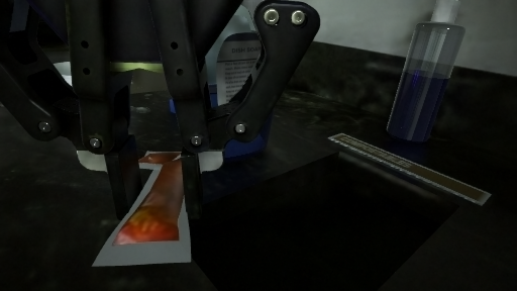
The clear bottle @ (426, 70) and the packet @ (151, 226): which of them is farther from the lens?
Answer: clear bottle
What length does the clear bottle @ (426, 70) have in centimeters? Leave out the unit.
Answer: 15.1
